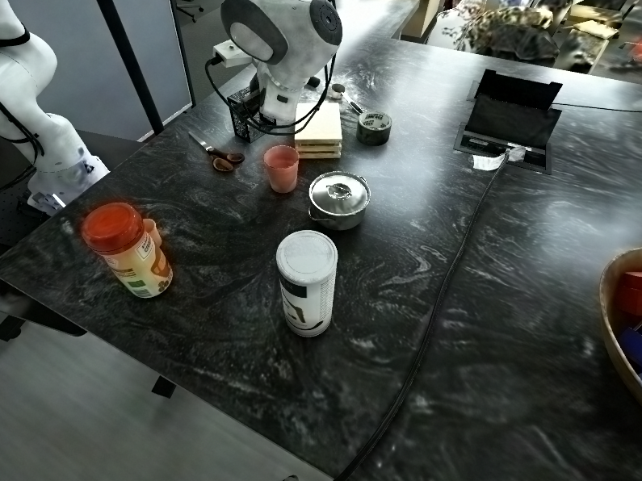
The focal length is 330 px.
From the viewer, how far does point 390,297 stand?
585 mm

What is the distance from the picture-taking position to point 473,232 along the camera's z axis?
66.8cm

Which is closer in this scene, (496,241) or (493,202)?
(496,241)

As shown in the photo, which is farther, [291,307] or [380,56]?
[380,56]

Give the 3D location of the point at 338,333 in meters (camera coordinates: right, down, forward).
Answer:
(0.029, 0.141, 0.548)

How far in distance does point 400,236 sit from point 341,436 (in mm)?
352

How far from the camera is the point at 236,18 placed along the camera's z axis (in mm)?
431

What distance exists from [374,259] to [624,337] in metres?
0.373

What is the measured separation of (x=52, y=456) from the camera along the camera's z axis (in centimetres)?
128.0

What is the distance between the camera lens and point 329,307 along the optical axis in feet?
1.607

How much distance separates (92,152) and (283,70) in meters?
0.860

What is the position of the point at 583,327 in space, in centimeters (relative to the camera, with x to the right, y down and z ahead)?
(42.5, 13.2, 56.3)

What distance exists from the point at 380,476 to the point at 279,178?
50.4cm

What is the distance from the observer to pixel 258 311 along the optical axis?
0.565m

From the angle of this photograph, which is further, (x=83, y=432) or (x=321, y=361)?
(x=83, y=432)

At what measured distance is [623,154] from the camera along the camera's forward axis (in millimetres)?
817

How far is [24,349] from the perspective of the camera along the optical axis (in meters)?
1.483
